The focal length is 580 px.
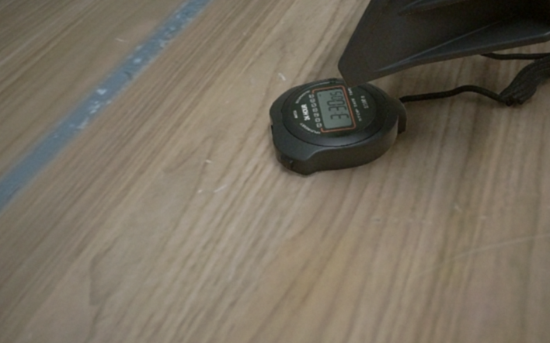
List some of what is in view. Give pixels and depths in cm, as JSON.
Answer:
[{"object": "black stopwatch", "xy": [367, 122], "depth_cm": 29.3}]

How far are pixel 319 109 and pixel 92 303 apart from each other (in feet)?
0.48

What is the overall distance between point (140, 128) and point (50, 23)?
6.68 inches

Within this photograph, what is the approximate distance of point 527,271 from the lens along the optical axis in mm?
239

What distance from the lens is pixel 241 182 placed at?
0.30 m

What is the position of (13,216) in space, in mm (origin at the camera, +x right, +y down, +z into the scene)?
(-133, 23, 299)

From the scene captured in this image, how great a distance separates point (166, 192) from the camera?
29.9cm

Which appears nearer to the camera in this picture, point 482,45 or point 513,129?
point 482,45

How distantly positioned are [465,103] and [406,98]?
0.03 metres

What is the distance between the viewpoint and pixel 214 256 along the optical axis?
265 mm

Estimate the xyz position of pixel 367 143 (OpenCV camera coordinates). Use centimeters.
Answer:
(4.6, -1.4, 28.5)

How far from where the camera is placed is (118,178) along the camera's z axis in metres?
0.31

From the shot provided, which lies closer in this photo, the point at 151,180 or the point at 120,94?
the point at 151,180

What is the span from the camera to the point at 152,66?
38.9 cm

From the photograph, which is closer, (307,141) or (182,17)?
(307,141)

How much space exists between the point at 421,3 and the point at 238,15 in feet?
0.80

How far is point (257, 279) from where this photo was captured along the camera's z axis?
25.3 centimetres

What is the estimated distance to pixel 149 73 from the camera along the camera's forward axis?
1.256 ft
